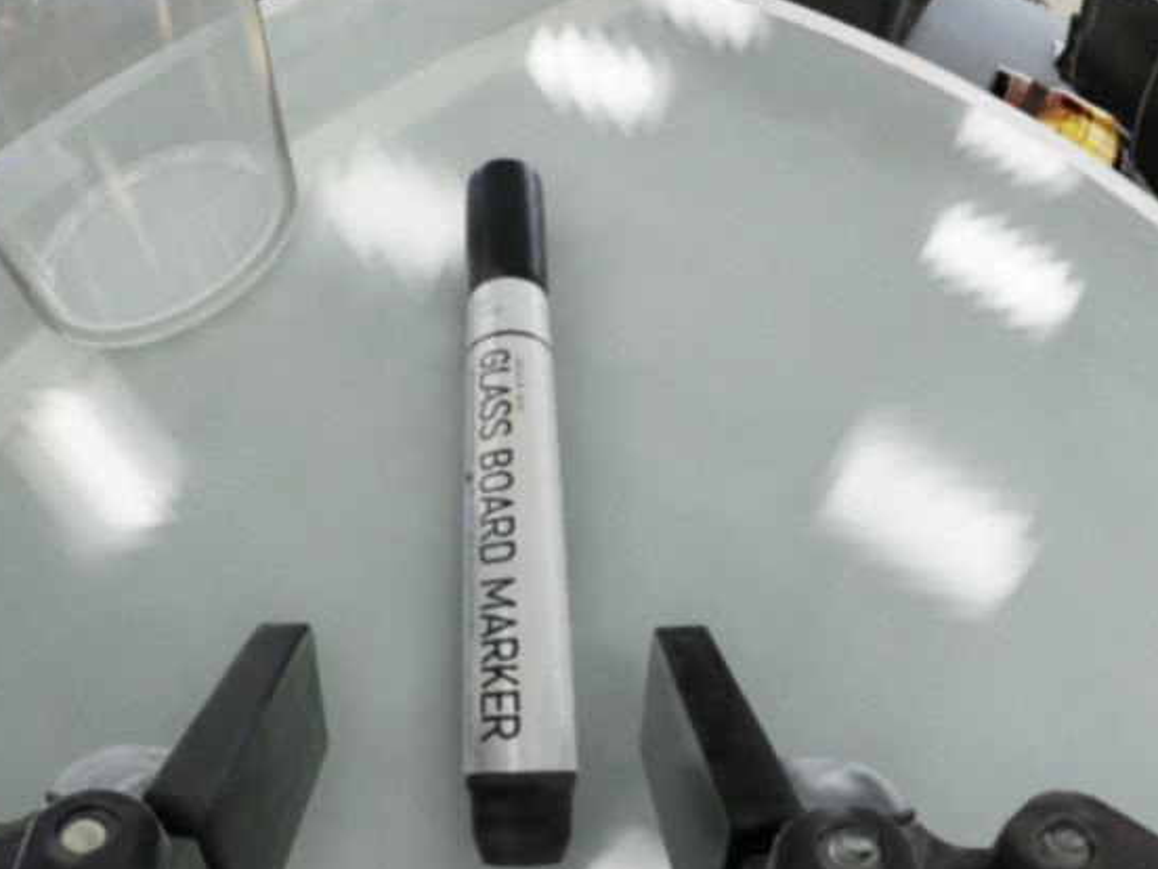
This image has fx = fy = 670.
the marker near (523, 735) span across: 1.5 centimeters
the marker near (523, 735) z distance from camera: 7.9 centimeters
